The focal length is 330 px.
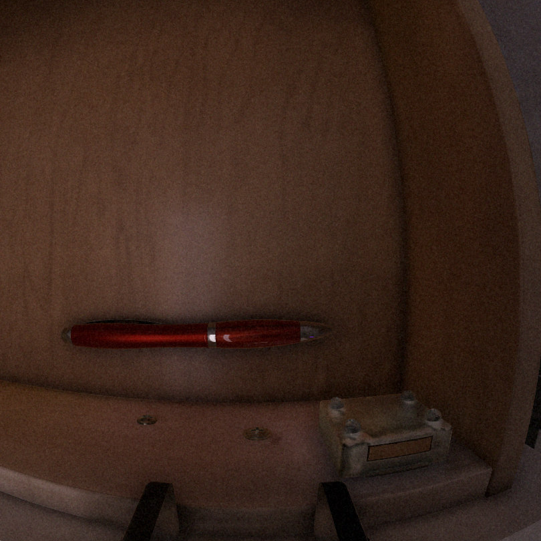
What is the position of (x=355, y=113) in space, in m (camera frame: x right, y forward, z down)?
(0.048, 0.162, -0.086)

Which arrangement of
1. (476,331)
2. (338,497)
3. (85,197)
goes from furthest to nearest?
1. (85,197)
2. (476,331)
3. (338,497)

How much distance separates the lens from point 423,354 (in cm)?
13.8

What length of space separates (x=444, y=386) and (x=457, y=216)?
69mm

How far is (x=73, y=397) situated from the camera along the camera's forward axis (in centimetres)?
14.2

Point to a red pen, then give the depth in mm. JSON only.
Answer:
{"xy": [145, 331], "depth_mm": 141}

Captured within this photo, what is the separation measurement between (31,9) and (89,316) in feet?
0.842

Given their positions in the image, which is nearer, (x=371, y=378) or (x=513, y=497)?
(x=513, y=497)

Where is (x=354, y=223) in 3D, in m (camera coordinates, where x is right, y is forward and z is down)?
(0.042, 0.160, -0.024)

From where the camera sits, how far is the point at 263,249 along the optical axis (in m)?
0.157

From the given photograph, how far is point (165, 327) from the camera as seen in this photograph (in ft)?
0.470

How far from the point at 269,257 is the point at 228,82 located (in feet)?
0.326

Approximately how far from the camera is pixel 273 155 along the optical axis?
6.24 inches

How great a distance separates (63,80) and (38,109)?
0.080 ft

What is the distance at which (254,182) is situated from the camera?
0.517ft

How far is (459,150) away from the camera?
0.106 m

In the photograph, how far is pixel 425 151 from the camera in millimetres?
132

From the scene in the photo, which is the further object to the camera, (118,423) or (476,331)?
(118,423)
